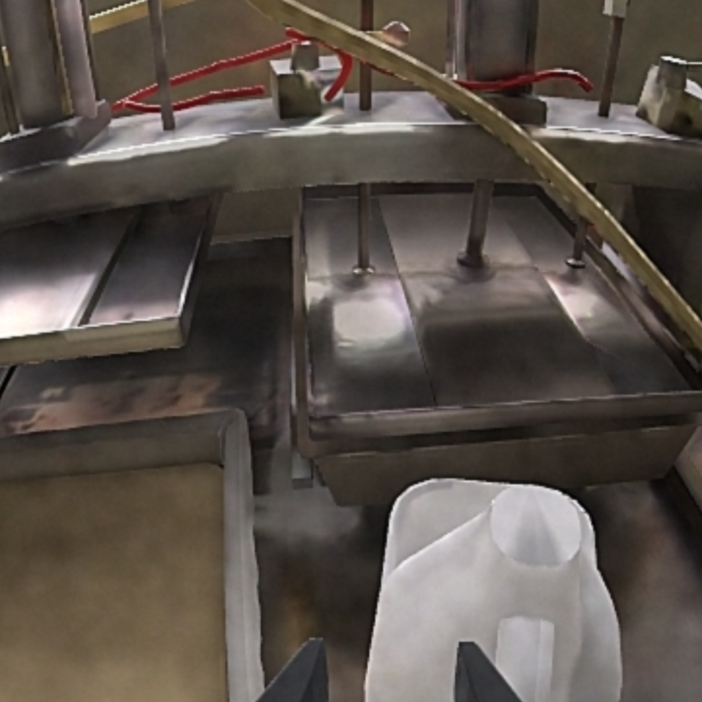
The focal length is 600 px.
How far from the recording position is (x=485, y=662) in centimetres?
8.6

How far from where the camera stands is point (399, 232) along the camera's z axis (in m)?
0.70

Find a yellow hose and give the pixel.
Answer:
(613,232)

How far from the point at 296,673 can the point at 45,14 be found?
0.55 m

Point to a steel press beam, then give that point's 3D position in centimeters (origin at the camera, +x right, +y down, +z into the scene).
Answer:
(137, 162), at (-18.7, -16.7, 48.5)

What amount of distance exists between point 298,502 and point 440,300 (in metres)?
0.23

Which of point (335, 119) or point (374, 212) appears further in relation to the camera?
point (374, 212)

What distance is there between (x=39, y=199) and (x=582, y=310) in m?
0.54

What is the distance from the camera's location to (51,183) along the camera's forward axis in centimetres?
48.4

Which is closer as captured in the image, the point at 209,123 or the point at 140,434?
the point at 140,434

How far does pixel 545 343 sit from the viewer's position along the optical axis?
0.52 metres

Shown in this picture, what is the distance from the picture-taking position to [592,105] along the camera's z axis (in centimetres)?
59.4

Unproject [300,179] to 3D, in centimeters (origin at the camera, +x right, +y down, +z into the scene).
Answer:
(-4.6, -15.1, 51.2)

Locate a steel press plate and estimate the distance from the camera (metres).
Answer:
(403, 265), 0.633 metres

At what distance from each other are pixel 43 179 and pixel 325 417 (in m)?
0.34

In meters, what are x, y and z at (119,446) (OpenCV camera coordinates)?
(-0.186, 0.072, 0.451)

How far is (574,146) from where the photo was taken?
507mm

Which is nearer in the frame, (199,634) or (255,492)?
(199,634)

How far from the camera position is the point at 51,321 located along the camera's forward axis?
39.9cm

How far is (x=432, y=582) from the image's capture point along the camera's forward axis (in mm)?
220
